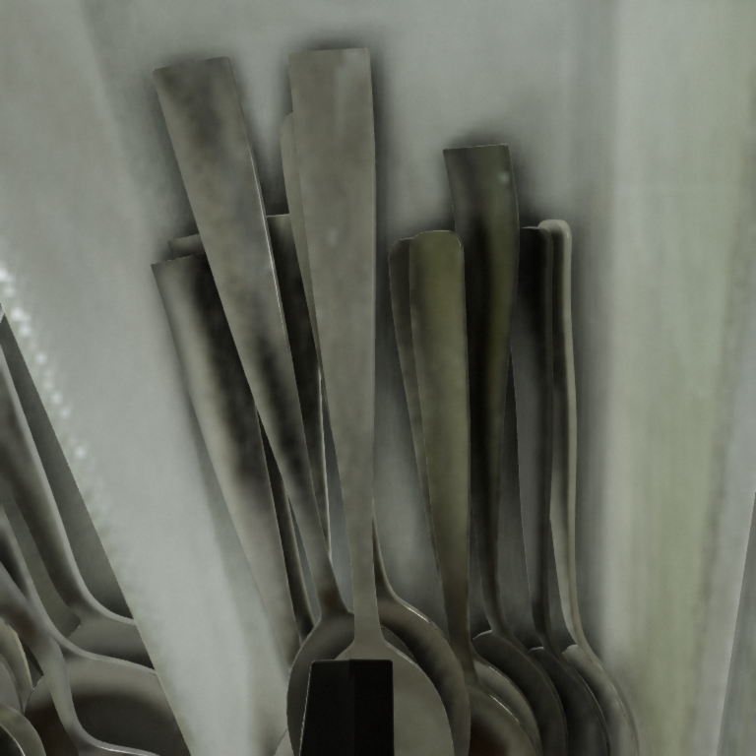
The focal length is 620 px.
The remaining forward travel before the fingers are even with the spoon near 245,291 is 6 cm.
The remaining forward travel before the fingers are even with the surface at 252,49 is 7 cm.
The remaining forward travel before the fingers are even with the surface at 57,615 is 8 cm.
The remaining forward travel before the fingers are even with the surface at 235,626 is 6 cm.
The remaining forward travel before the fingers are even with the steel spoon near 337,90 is 6 cm.
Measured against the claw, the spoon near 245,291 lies left.
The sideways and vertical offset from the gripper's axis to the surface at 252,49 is 2 cm to the left and 10 cm up.
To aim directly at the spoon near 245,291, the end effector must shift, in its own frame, up.
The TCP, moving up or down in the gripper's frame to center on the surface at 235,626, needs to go 4 cm down.
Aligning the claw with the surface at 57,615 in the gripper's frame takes 10 cm to the left and 6 cm down.
